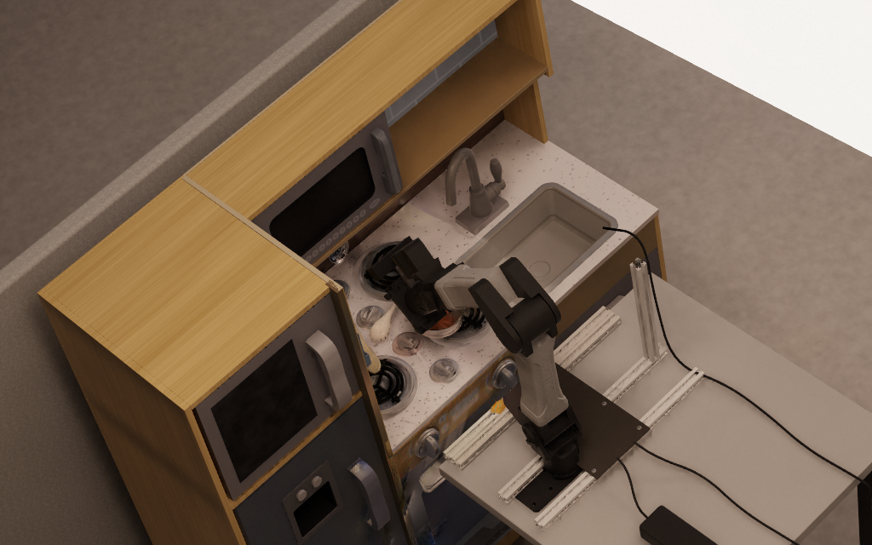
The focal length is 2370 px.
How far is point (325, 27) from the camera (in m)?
4.15
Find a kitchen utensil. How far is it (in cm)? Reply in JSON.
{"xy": [384, 328], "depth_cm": 421.7}
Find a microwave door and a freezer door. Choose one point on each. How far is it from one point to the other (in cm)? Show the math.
Microwave door: at (358, 183), depth ≈ 403.5 cm
Freezer door: at (318, 375), depth ≈ 382.9 cm
Gap across the image ≈ 32.2 cm
Depth gap = 403.5 − 382.9 = 20.6 cm
Total distance = √(gap across the image² + depth gap²) = √(32.2² + 20.6²) = 38.2 cm
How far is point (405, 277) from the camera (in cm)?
399.4
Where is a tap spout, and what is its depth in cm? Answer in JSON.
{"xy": [456, 163], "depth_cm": 420.0}
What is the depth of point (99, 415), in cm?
404.5
